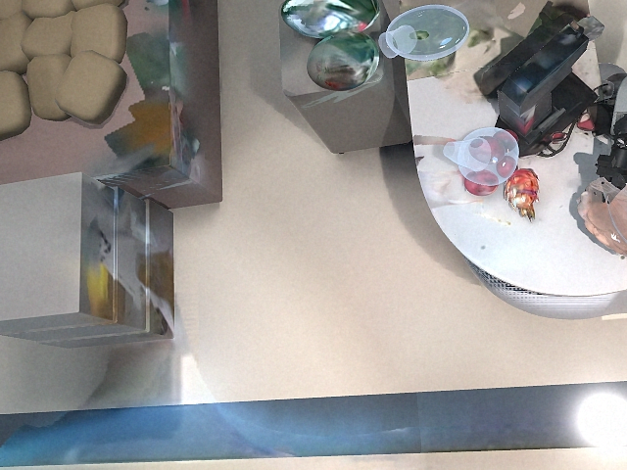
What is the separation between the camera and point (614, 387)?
313.7 centimetres

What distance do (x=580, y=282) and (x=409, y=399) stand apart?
3.625ft

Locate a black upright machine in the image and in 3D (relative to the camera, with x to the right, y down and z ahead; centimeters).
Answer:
(533, 86), at (64.2, -43.3, 230.2)

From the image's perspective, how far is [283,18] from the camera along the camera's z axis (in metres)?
2.958

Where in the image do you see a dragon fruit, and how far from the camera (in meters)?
(525,183), 2.536 meters

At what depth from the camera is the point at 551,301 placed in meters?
2.819

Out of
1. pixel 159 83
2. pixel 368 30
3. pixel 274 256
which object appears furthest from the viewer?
pixel 274 256

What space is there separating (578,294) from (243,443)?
1707 mm

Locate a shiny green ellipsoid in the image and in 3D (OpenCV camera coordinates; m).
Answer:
(347, 64), at (0.122, -0.615, 2.838)

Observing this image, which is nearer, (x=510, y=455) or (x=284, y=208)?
(x=510, y=455)

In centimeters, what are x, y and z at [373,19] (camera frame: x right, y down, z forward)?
(21.9, -78.4, 286.4)

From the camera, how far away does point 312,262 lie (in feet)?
11.865

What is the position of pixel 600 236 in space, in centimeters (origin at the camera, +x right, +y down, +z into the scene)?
(86.4, 0.4, 237.9)

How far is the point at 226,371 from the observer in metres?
3.613

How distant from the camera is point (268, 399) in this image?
3525 mm

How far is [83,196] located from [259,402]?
1195 mm

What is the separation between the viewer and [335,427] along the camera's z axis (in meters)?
3.413

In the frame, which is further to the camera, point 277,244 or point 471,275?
point 277,244

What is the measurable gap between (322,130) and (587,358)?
143.6 cm

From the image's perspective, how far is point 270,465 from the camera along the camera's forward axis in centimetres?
345.6
